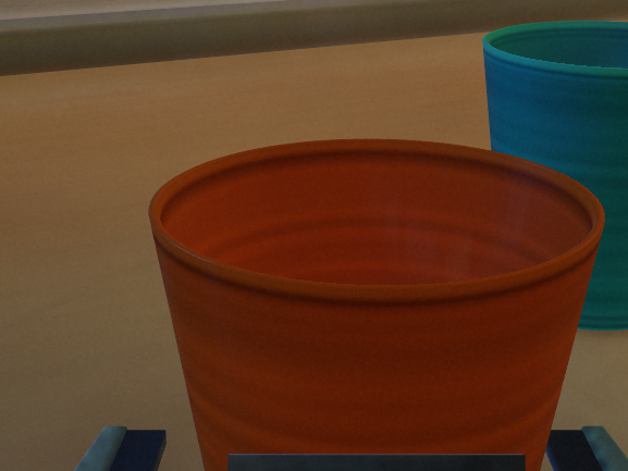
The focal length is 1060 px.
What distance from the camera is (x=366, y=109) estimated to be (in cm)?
58.4

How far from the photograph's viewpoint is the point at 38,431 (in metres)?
0.271

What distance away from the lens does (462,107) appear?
0.588 meters

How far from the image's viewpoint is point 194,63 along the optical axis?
2.295 feet

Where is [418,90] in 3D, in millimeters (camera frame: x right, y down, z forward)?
(62, -85, 625)

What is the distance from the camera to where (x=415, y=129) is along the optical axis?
54.3 centimetres

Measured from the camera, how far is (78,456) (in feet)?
0.851

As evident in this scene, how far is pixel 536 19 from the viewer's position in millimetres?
858

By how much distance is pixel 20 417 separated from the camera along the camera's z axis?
0.277 m

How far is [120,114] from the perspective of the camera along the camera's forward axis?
57.4 cm
